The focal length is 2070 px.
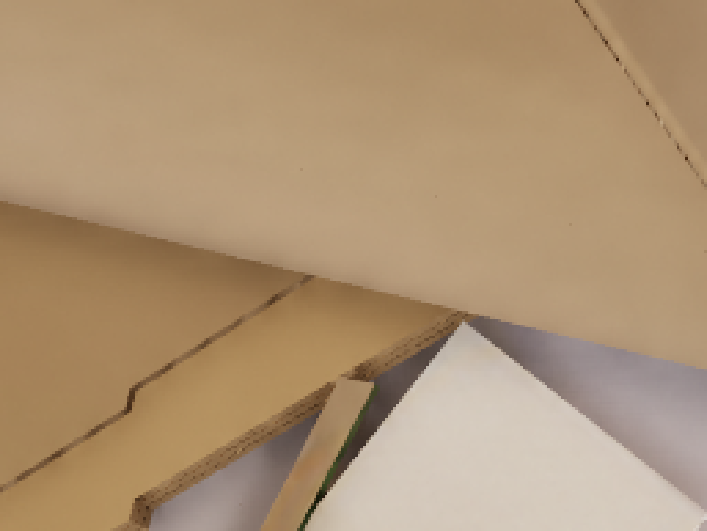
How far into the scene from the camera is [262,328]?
1.051 ft

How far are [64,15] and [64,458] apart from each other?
0.107 meters

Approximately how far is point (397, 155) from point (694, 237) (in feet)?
0.116

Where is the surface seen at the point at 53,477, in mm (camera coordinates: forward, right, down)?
(327, -48, 34)

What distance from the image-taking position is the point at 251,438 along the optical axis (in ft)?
1.039

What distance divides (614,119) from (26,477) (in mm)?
153

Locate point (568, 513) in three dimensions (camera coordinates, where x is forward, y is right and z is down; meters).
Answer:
(0.291, 0.030, 0.034)

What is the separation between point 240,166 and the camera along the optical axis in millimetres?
272

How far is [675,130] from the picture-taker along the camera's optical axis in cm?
20.5

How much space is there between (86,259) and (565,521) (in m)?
0.094

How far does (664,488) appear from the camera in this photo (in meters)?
0.286

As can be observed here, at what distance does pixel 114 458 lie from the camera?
323 millimetres

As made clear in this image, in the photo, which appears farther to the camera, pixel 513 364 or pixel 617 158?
pixel 513 364

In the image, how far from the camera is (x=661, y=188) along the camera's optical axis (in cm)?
22.1

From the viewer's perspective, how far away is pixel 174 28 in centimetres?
22.9
